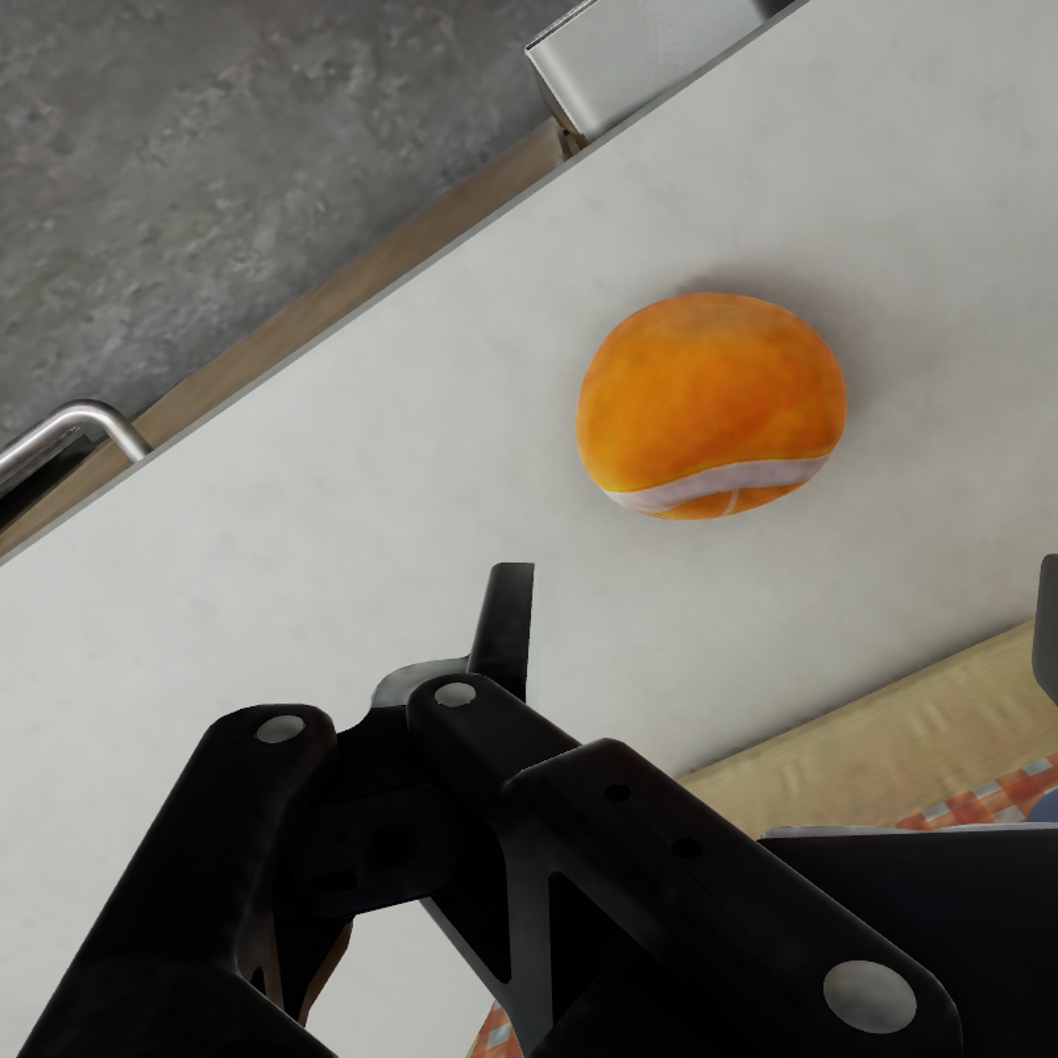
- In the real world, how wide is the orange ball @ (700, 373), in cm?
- Around 5.1 cm, I'd say.
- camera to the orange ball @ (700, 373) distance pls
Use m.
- The camera is 0.183 m from the orange ball @ (700, 373).
